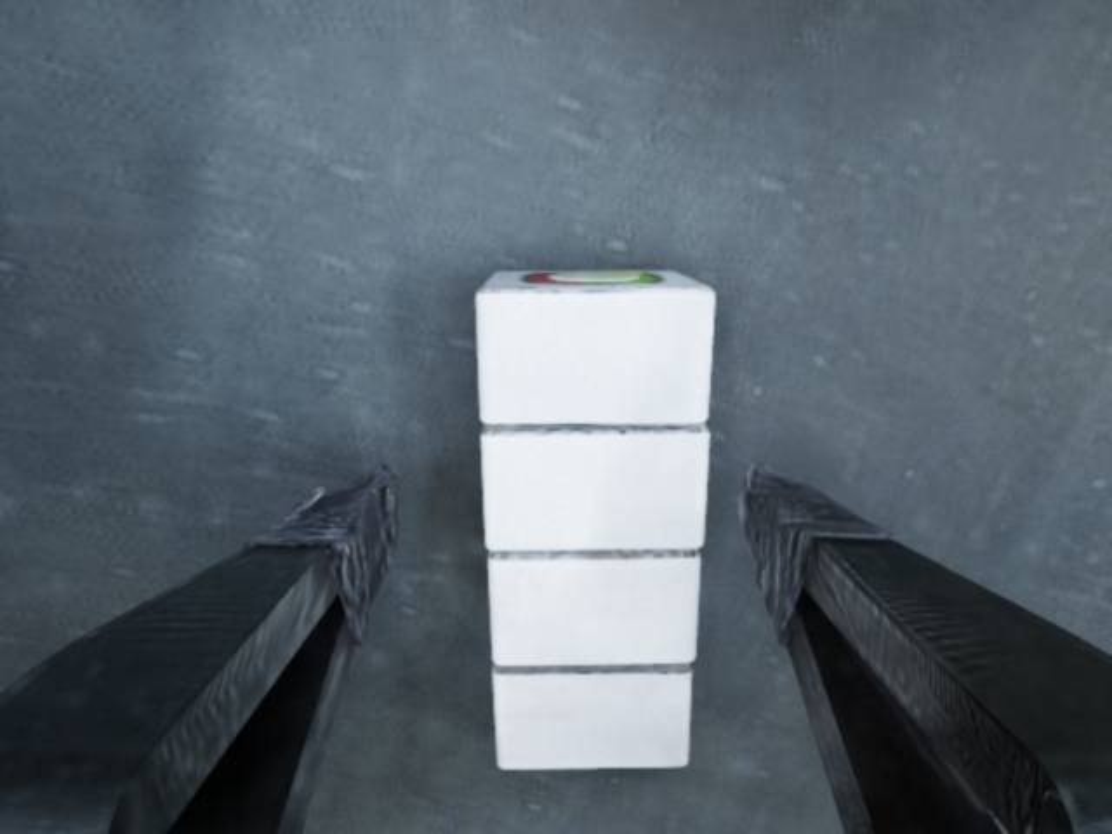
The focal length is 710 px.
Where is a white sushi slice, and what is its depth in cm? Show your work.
Position in the image: (569, 480)
Edge pixels: (483, 488), (706, 486)
Apparent size = sqrt((706 - 483)^2 + (488 - 486)^2) = 223 px
Physical size: about 3.6 cm
Distance = focal length * physical size / apparent size = 710 * 3.6 / 223 = 11.5 cm
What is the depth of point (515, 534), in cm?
11.8
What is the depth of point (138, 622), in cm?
8.3
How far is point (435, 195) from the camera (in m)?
0.139
